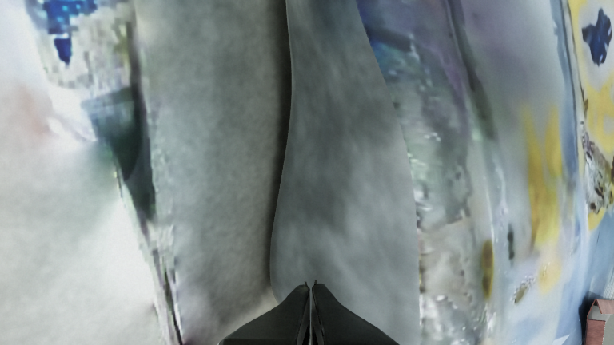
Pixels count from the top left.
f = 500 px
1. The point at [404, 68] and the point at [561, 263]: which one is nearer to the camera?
point at [404, 68]
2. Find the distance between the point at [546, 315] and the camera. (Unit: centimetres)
27.8
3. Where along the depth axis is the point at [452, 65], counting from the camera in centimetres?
23.0
